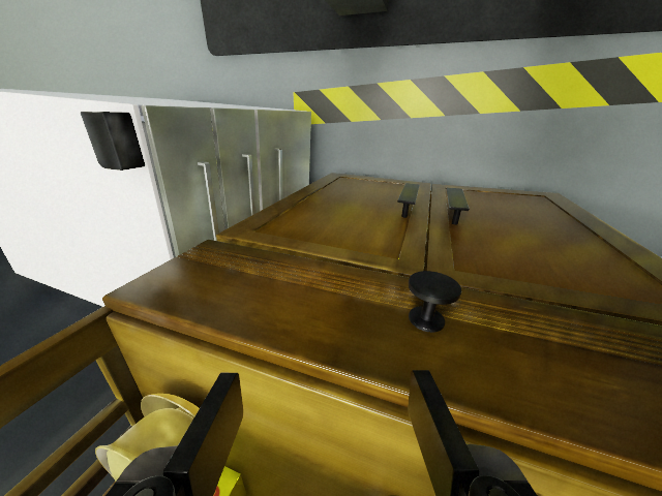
Give me the range from the camera to the black block at (121, 136). In m, please.
Answer:
about 0.351 m
Give me the depth of the wooden furniture at (378, 331). In m, please.
Answer:
about 0.239 m
So how far away from us is pixel (309, 249) in this picture (m)?
Answer:
about 0.382 m
Depth to pixel (261, 157), please. In m, please.
Answer:
about 0.633 m
